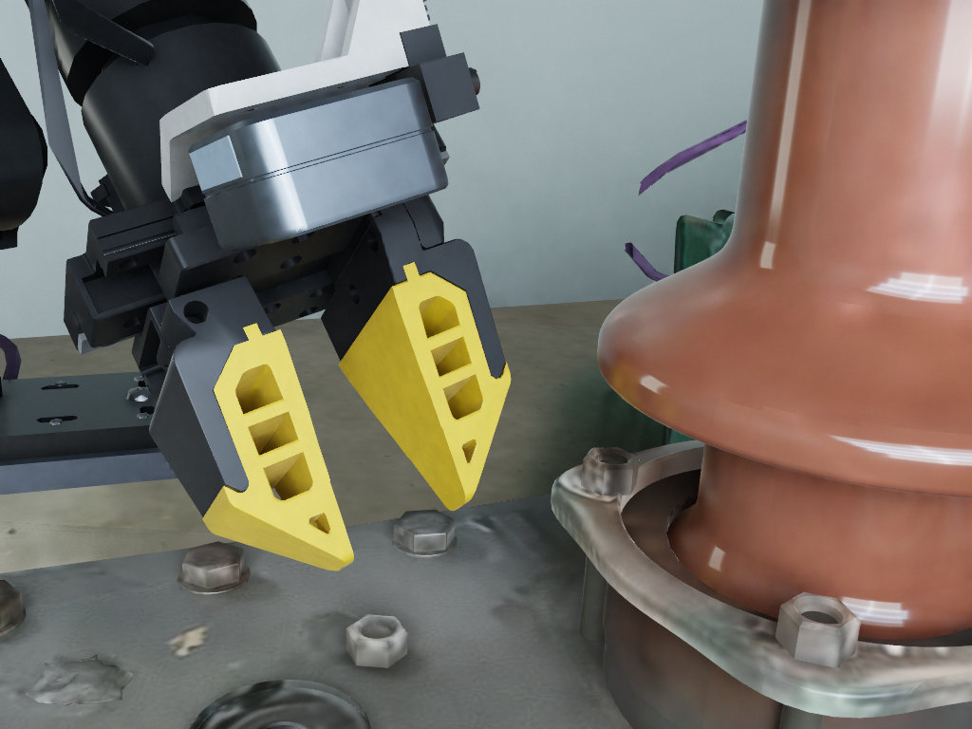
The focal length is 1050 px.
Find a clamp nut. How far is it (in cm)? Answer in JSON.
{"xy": [599, 472], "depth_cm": 29.2}
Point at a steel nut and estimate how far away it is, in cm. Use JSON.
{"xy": [381, 637], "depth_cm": 30.5}
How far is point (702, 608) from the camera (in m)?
0.239
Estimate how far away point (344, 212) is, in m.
0.203
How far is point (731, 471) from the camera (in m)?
0.263
